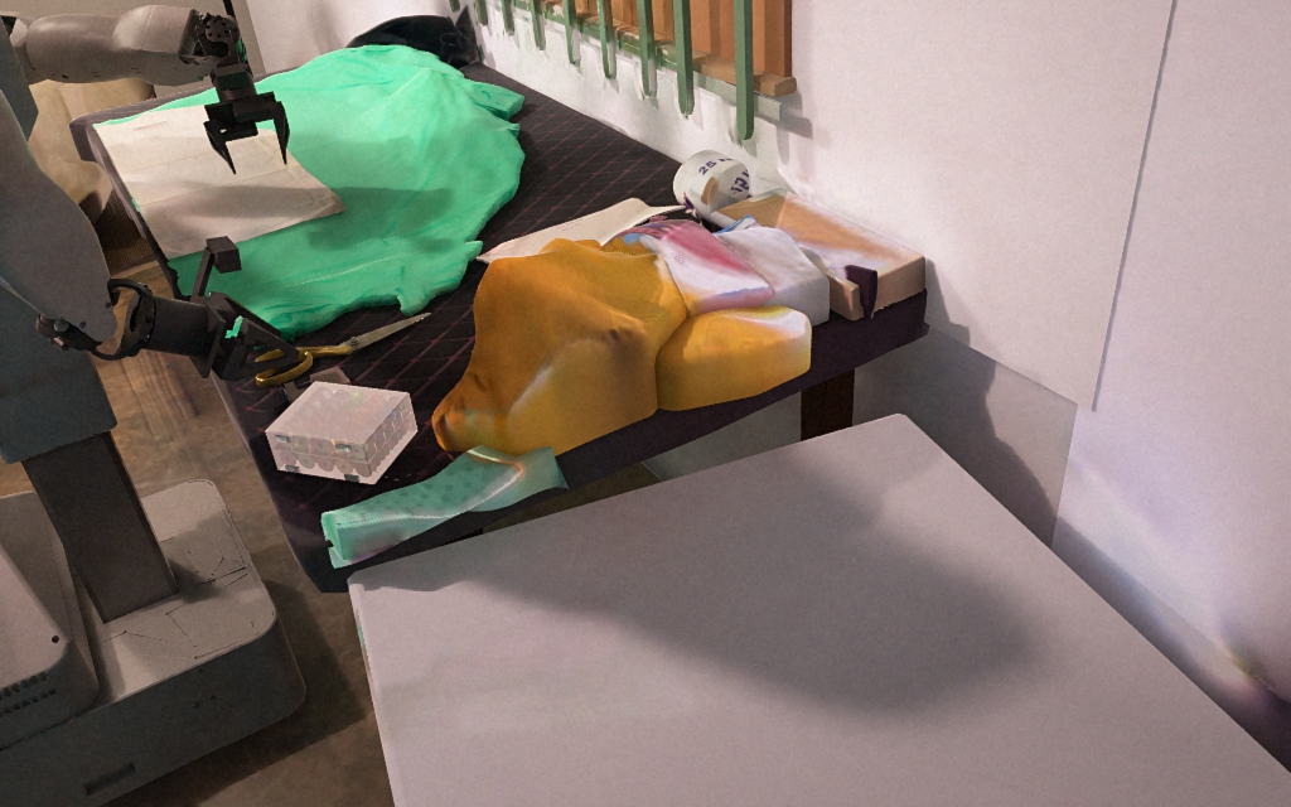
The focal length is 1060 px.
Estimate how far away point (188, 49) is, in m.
1.663
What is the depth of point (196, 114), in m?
2.172
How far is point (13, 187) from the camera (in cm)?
90.3
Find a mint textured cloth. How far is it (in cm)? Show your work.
Location: (378, 516)
Edge pixels: (325, 535), (554, 457)
Size in the image = sqrt((554 - 325)^2 + (535 - 457)^2) = 242 px
Physical size ≈ 24.2 cm
Depth = focal length * physical size / size in the image = 1060 * 24.2 / 242 = 106.0 cm
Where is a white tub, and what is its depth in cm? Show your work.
Location: (707, 188)
Edge pixels: (678, 202), (742, 162)
Size in the image = sqrt((742 - 678)^2 + (202 - 162)^2) = 75 px
Physical size ≈ 10.9 cm
Depth = focal length * physical size / size in the image = 1060 * 10.9 / 75 = 154.1 cm
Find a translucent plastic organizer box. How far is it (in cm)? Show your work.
Location: (356, 436)
Edge pixels: (272, 423), (409, 440)
Size in the image = sqrt((409 - 272)^2 + (440 - 423)^2) = 138 px
Physical size ≈ 14.2 cm
Depth = focal length * physical size / size in the image = 1060 * 14.2 / 138 = 109.1 cm
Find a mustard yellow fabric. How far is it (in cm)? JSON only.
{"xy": [596, 361], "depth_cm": 110.3}
